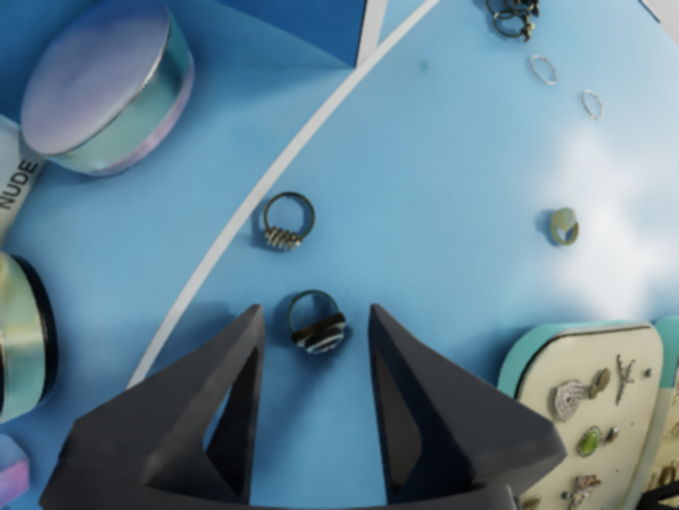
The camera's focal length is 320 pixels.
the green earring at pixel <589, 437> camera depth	0.096 m.
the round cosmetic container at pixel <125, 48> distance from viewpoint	0.076 m.
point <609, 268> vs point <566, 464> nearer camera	Point <566, 464>.
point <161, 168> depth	0.106 m.
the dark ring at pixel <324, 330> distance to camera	0.109 m.
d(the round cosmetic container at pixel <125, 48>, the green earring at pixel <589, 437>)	0.236 m.
